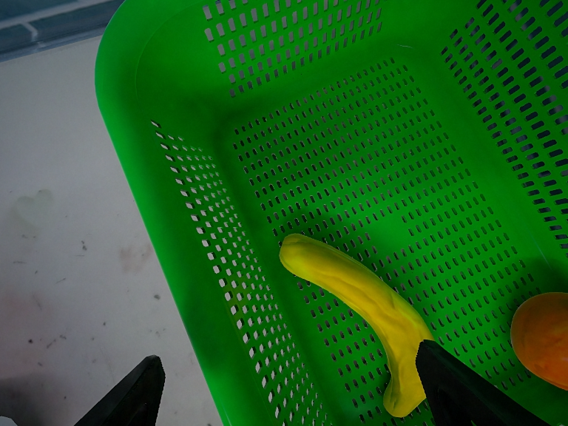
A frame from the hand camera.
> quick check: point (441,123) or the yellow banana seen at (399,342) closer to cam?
the yellow banana seen at (399,342)
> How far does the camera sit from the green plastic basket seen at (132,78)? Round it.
roughly 13 cm
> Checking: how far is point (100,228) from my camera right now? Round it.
roughly 21 cm
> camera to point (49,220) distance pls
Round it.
roughly 22 cm
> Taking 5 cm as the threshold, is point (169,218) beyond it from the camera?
yep
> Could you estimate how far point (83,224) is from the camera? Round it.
roughly 22 cm
